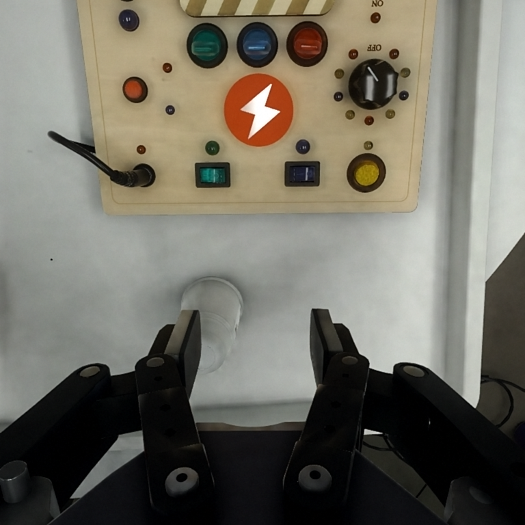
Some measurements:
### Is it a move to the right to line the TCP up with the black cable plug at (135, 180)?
No

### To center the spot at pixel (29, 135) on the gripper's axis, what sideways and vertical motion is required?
Left: 14.8 cm / up: 6.7 cm

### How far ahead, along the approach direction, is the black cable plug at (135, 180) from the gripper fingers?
8.5 cm

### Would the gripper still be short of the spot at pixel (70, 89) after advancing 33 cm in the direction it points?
No

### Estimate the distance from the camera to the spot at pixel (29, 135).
29.6 cm

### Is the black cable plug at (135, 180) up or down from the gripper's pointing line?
Up

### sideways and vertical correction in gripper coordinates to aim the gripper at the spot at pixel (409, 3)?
Right: 8.1 cm / up: 13.7 cm

